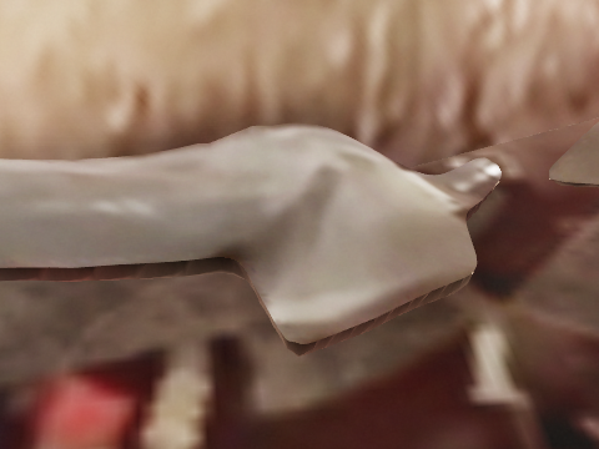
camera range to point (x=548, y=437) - 20.3 cm
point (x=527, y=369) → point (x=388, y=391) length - 3.0 cm
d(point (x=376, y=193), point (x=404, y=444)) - 5.6 cm
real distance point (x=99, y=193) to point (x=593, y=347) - 11.1 cm
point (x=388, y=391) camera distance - 21.4 cm
